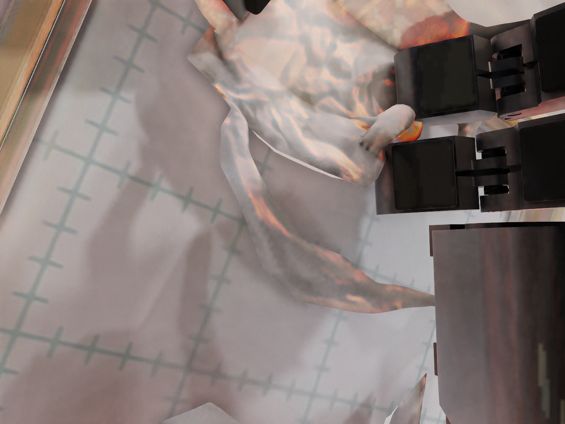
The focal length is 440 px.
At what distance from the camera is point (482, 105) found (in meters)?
0.130

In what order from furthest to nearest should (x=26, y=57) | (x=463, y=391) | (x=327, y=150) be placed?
(x=327, y=150)
(x=26, y=57)
(x=463, y=391)

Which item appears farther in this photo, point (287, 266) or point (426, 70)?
point (426, 70)

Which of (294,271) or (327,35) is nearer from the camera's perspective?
(294,271)

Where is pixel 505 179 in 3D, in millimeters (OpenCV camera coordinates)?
(68, -10, 132)

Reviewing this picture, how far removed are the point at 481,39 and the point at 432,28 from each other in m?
0.018

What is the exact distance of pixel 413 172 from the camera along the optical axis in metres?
0.134

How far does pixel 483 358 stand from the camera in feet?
0.127

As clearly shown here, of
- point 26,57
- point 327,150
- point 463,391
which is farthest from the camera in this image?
point 327,150

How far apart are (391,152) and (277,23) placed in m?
0.052

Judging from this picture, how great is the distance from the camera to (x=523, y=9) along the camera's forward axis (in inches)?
8.01

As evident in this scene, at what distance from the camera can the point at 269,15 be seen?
12.5 centimetres

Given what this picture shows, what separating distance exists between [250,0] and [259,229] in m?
0.057

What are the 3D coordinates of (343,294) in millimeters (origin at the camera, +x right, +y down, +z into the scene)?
(14, 19, 102)

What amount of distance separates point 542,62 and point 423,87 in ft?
0.102

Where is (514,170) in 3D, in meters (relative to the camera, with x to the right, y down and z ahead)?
(0.069, -0.012, 0.130)

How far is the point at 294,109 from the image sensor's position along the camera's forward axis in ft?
0.437

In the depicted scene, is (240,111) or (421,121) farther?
(421,121)

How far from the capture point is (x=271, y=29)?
0.409 ft

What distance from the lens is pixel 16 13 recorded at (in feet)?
0.313

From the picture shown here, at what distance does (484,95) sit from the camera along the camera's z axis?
0.131m

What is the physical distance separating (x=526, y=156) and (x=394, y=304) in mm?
54

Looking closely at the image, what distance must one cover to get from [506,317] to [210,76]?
0.101 metres
